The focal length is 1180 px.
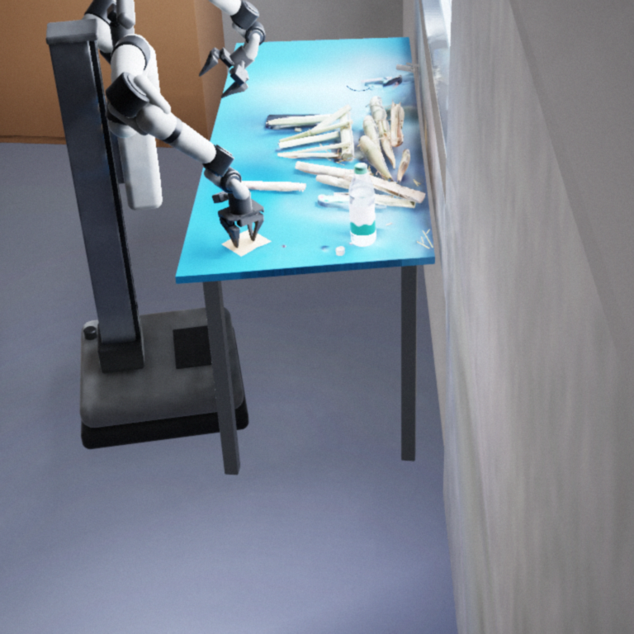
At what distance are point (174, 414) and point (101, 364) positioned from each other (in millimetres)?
268

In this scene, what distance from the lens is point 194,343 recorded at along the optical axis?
11.733ft

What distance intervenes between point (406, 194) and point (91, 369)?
1.093m

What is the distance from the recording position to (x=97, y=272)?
3.316m

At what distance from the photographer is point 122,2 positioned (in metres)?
2.943

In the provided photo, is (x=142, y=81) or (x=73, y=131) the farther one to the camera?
(x=73, y=131)

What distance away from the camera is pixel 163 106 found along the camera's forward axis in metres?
2.670

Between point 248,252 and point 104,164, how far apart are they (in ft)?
1.596

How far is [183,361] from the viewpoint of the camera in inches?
137.90

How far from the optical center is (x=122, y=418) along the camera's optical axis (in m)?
3.385

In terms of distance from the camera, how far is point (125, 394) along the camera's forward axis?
3398mm

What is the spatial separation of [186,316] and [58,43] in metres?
1.062

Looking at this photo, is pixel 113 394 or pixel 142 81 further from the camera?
pixel 113 394

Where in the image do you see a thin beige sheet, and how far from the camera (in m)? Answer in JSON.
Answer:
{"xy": [243, 245], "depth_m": 3.008}

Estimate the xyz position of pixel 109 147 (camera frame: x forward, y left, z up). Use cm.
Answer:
(311.9, 55.0, 44.9)

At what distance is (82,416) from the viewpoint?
3.380 meters

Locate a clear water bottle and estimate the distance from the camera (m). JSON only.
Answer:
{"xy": [358, 212], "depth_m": 2.917}

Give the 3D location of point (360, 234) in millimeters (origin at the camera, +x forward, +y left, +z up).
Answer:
(2954, -109, 208)
